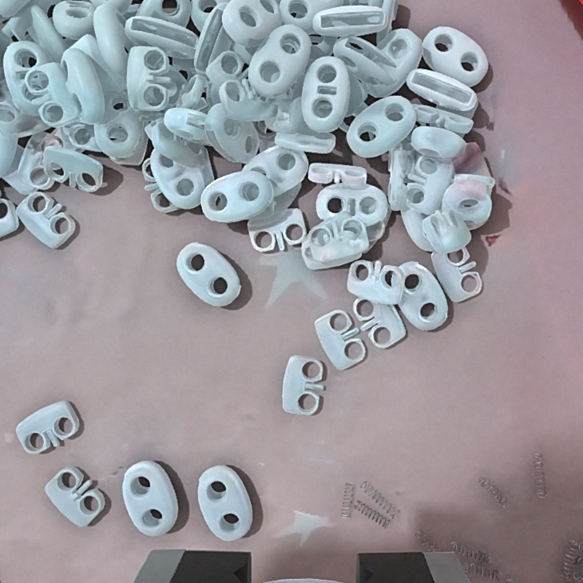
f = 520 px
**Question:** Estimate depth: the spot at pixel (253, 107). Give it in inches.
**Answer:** 5.9 in

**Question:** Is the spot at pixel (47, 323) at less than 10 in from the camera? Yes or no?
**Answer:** Yes

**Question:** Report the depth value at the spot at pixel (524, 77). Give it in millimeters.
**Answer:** 159 mm

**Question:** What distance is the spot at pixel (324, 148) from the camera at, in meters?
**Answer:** 0.151 m

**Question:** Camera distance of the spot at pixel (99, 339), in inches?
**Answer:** 6.7 in

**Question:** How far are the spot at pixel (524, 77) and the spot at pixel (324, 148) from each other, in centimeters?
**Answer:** 7.1 cm

